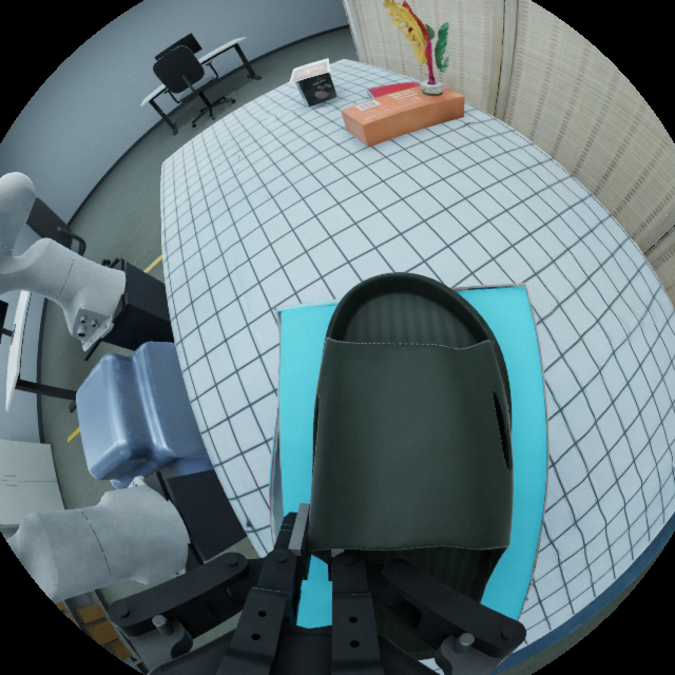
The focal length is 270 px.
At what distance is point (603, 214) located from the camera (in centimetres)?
23.5

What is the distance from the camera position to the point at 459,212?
0.979ft

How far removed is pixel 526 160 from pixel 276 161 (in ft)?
1.453

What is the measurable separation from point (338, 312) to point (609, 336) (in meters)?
0.332

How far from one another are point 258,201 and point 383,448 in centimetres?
43.0

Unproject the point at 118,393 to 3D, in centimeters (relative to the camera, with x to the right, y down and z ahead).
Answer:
(-39.4, 10.2, 36.2)

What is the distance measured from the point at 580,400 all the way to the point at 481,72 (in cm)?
68.4

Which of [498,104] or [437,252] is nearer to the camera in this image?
[437,252]

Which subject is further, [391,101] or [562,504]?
[391,101]

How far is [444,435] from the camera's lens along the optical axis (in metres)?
0.092

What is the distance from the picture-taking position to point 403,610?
0.201ft

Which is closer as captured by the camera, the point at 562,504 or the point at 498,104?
the point at 562,504

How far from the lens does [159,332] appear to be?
22.27 inches

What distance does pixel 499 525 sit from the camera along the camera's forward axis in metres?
0.076

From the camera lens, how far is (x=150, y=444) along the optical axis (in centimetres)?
37.0

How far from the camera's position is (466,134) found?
1.084 ft

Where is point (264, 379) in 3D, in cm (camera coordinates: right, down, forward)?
(-8.6, 4.9, 30.5)
